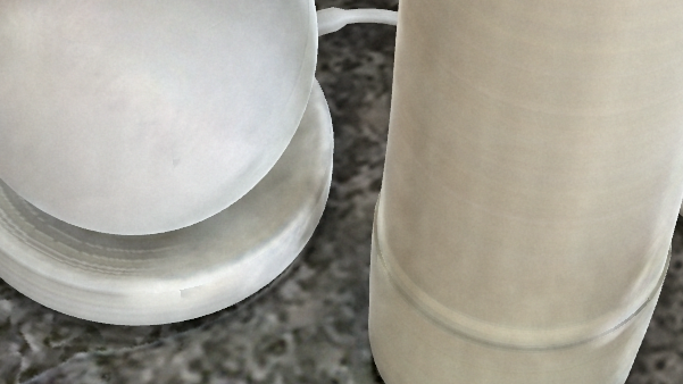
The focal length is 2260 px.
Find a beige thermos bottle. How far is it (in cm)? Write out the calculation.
Pixel: (559, 270)
Endpoints: (382, 180), (678, 214)
Size in the image = sqrt((678 - 382)**2 + (214 - 180)**2) = 298 px
True size ~ 7.1 cm
Distance = focal length * true size / size in the image = 2260 * 7.1 / 298 = 53.8 cm
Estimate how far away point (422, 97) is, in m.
0.506
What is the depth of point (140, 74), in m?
0.555
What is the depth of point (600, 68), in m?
0.467
